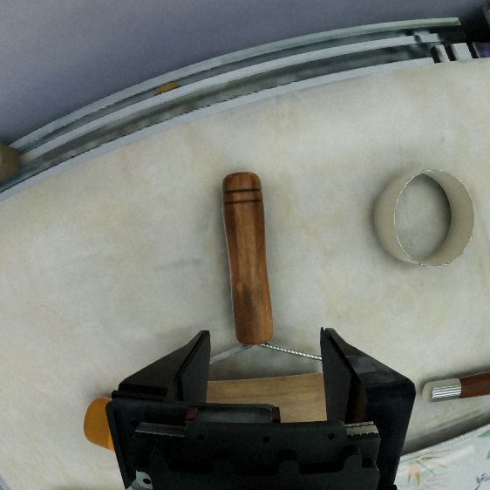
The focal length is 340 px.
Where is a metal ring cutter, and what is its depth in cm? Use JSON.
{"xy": [454, 192], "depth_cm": 22.5}
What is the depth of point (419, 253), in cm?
24.4
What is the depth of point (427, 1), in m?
0.24
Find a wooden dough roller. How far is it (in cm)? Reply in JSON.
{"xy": [258, 316], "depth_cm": 21.6}
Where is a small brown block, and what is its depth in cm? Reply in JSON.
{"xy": [5, 158], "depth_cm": 26.1}
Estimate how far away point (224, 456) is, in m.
0.09
